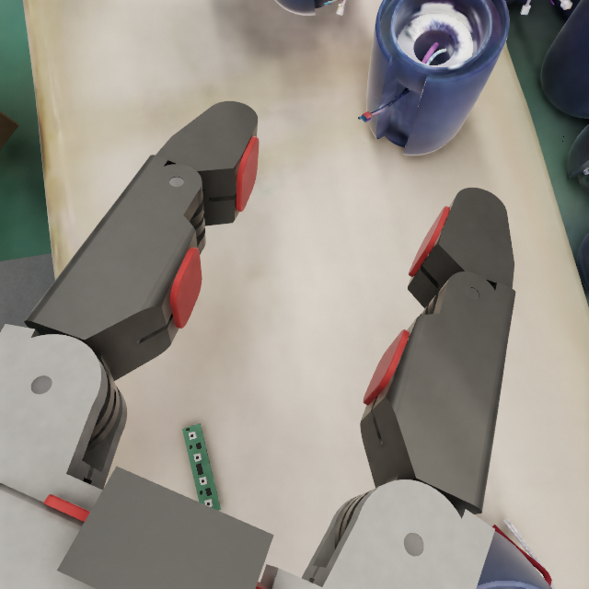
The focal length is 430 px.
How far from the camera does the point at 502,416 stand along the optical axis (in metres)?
0.36

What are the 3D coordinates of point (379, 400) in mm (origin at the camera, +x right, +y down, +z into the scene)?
(31, 39, 156)

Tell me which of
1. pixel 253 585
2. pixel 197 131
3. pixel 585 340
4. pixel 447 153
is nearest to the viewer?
pixel 253 585

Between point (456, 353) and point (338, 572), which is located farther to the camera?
point (456, 353)

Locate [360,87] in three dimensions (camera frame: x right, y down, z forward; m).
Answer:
(0.063, -0.198, 0.409)

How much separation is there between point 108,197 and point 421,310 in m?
0.32

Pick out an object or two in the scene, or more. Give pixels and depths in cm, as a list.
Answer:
- green circuit board (195, 444): 37.4 cm

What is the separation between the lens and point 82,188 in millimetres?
426

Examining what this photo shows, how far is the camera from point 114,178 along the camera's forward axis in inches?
16.68

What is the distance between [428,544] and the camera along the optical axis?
0.12m

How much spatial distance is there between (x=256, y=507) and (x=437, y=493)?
0.907ft

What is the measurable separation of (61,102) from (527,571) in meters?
0.56

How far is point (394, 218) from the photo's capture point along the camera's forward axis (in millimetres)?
389

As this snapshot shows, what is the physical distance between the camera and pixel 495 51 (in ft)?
0.92

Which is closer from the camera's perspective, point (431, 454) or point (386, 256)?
point (431, 454)

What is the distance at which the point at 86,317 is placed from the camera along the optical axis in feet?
0.47

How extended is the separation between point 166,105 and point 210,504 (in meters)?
0.38

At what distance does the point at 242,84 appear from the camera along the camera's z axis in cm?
42.3
